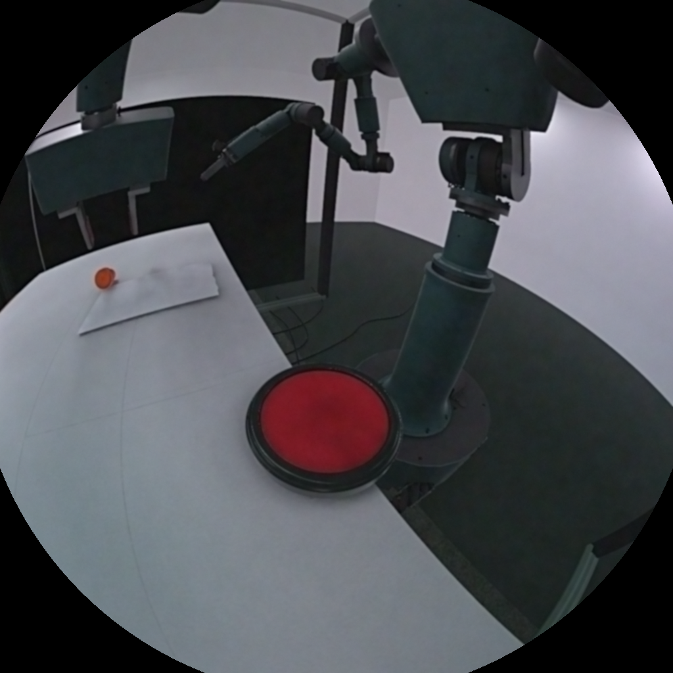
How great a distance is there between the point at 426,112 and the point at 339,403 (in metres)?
0.472

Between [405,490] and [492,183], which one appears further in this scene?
[405,490]

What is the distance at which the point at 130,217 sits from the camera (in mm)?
201

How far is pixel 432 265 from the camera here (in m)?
0.471

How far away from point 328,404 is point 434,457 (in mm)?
588

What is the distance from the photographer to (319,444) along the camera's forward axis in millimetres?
90

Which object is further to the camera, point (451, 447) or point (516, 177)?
point (451, 447)

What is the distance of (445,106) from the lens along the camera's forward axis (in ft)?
0.799

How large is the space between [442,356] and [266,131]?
661 mm

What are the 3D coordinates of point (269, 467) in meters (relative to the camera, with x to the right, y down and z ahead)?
(-0.025, 0.048, 0.080)

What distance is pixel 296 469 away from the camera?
79 mm

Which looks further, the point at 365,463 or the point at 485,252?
the point at 485,252

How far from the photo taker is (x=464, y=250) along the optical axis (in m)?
0.397

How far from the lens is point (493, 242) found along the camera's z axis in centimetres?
38.2

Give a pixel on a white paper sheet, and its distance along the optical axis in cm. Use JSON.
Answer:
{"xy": [198, 278], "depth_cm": 23.1}

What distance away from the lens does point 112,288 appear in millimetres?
207

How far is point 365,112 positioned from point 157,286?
2.289 feet

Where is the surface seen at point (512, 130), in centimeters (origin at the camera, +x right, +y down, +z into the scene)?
(26.5, -30.9, 21.3)
